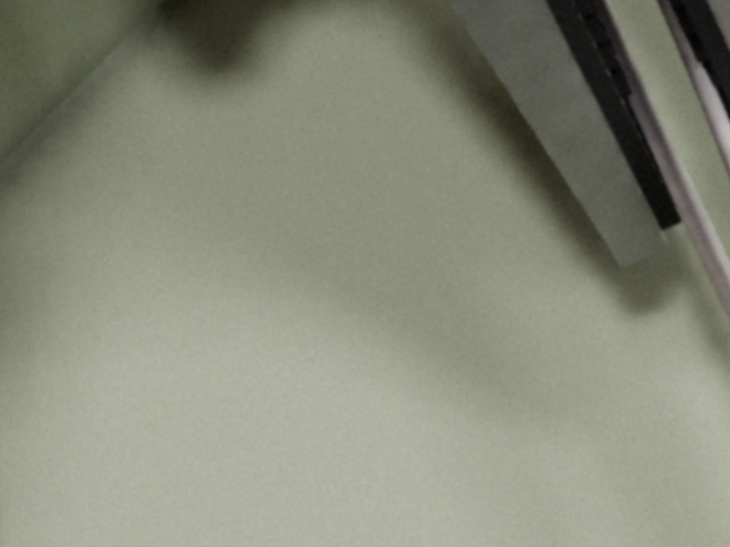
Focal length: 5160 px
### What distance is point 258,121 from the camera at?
around 529 mm

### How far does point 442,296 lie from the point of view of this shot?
around 514 mm

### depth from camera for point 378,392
around 510 mm

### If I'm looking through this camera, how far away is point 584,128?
around 440 mm

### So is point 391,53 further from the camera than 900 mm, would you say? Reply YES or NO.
NO

